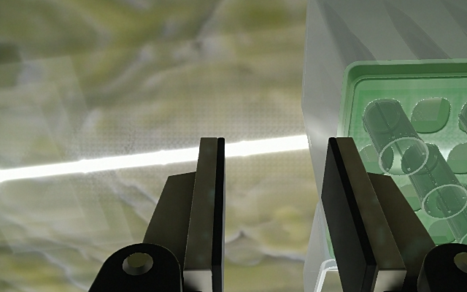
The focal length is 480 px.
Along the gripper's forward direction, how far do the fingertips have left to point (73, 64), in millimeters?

approx. 191 millimeters

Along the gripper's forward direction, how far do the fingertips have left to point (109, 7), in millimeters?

approx. 191 millimeters

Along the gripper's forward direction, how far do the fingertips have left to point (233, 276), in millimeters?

approx. 191 millimeters

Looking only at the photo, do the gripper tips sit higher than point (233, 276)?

yes

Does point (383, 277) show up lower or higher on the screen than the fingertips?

lower

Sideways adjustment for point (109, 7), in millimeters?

left by 80 millimeters

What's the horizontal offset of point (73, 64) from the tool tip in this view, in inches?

left by 4.3 inches

